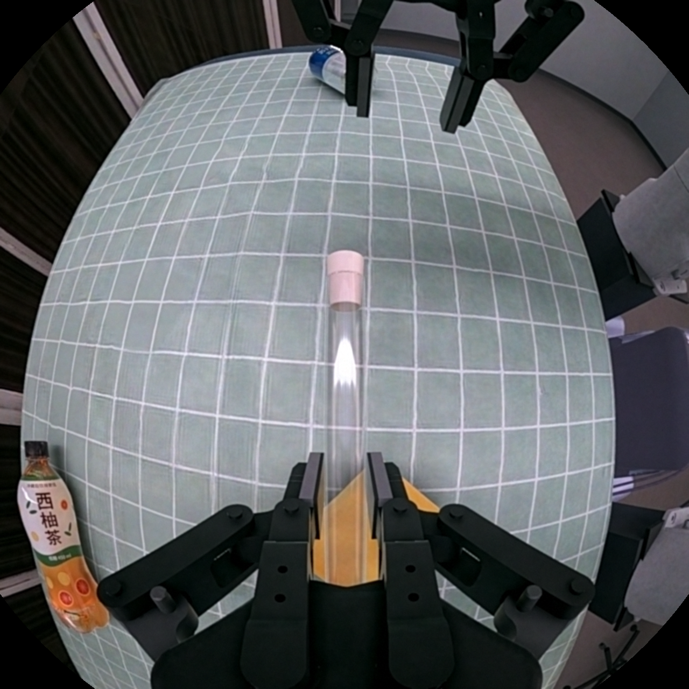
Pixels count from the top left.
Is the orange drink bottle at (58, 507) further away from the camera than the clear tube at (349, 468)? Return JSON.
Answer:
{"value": true}
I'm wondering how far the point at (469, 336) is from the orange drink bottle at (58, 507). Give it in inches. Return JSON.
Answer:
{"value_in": 16.3}
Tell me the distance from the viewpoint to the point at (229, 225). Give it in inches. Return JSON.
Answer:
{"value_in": 10.1}
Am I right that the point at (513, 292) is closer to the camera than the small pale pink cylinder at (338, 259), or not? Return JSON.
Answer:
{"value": false}
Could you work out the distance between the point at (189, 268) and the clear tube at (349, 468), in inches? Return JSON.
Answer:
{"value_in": 9.1}
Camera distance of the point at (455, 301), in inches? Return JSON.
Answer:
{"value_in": 9.4}
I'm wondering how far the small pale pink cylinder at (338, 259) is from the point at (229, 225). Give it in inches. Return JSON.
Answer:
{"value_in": 6.9}
